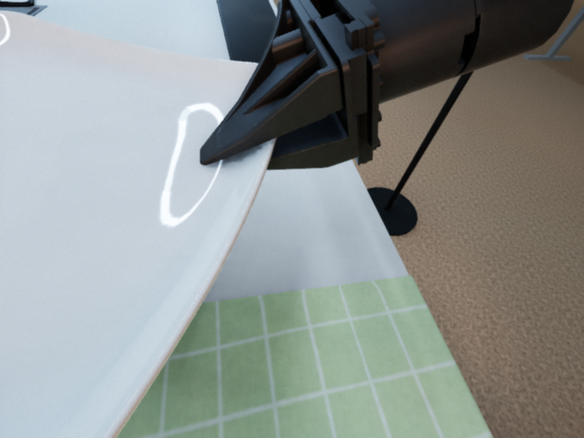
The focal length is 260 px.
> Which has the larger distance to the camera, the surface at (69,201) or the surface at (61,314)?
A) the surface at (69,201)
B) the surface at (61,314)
A
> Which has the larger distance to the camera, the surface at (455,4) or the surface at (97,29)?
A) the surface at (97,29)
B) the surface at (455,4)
A
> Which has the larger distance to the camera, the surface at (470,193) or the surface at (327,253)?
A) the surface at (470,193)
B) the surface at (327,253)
A
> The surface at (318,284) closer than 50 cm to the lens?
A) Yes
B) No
A
